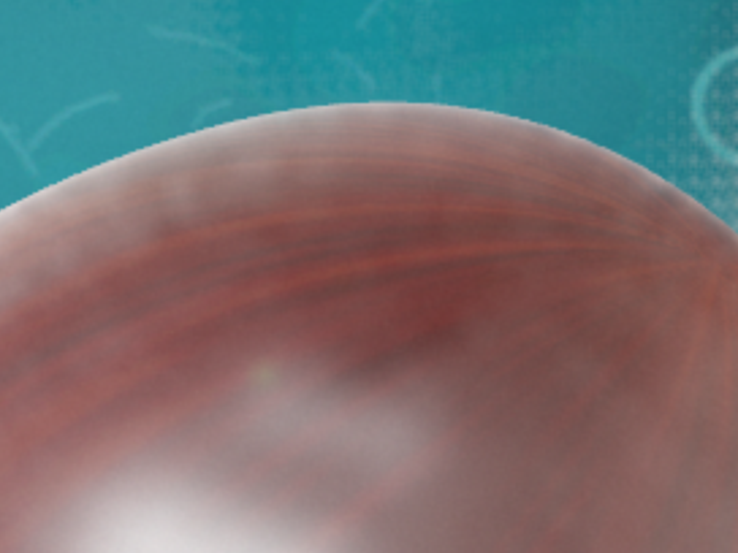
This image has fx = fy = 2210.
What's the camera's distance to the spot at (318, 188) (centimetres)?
Around 9.9 centimetres.
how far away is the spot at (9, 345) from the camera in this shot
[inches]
3.7 inches or so.
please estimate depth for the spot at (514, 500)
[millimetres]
The spot at (514, 500) sits about 88 millimetres away.
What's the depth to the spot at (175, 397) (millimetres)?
Estimated at 89 millimetres.
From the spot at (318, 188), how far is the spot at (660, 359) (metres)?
About 0.017 metres apart.
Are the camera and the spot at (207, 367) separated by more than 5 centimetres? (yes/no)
yes
